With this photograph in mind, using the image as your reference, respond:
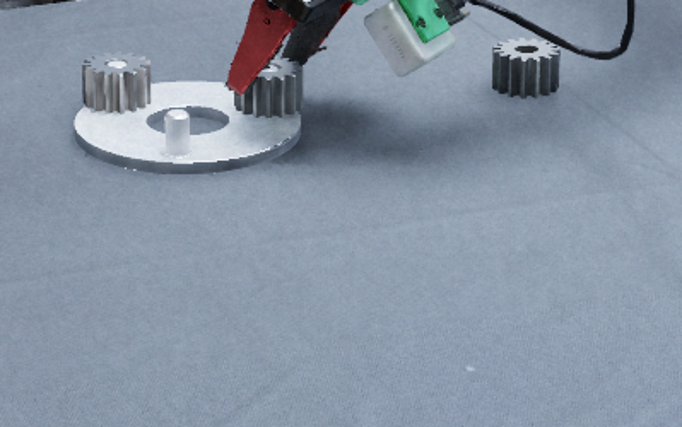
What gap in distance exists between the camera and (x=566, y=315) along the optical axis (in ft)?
5.270

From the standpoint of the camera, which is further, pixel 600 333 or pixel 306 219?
pixel 306 219

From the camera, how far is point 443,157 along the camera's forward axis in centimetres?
181.3

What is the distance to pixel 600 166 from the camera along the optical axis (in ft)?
5.910

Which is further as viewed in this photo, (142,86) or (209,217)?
(142,86)

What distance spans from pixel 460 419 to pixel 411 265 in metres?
0.189

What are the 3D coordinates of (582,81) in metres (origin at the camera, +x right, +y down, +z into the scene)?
(0.153, -0.084, 1.936)

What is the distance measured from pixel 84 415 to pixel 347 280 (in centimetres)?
21.0

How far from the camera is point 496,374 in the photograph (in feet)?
5.049

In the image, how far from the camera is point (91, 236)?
170.1 cm

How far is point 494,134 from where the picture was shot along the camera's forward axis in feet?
6.069

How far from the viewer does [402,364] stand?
1.550 metres

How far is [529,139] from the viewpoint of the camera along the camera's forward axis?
184.2cm

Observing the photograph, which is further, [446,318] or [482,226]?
[482,226]

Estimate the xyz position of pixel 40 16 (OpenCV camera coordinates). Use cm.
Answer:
(-20.3, -13.3, 204.9)

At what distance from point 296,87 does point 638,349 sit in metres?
0.370

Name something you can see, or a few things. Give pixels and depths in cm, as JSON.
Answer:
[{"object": "silver carrier plate", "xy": [122, 144], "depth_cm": 181.0}, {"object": "gear", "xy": [101, 87], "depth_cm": 185.6}]

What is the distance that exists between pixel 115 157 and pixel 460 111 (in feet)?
0.746
